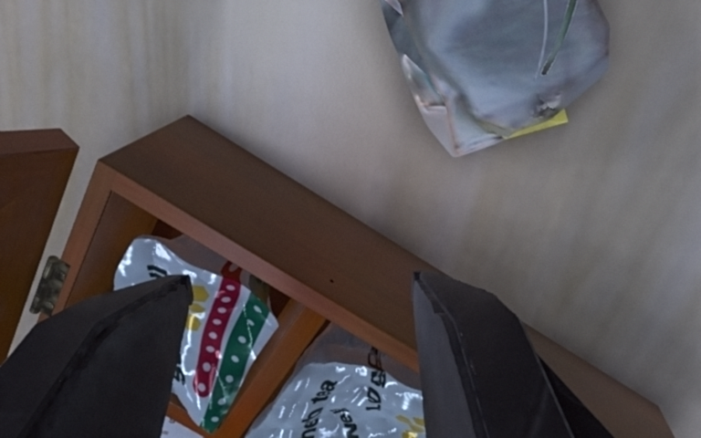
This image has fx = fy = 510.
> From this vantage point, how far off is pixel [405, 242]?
174 millimetres
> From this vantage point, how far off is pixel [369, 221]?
173 millimetres
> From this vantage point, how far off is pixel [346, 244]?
155 millimetres
